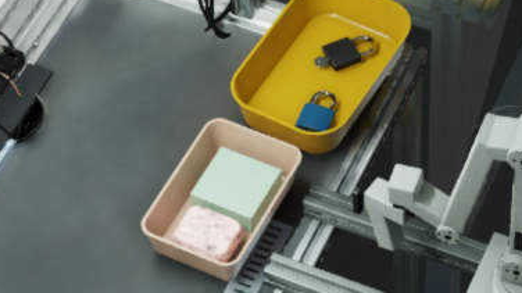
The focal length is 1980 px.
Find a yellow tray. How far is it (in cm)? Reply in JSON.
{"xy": [268, 70], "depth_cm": 253.6}
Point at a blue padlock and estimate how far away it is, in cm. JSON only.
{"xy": [313, 121], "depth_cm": 246.7}
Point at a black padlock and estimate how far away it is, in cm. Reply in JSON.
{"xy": [338, 53], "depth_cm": 254.0}
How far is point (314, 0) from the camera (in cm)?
258.7
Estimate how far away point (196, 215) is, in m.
2.37
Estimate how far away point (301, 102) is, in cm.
251.2
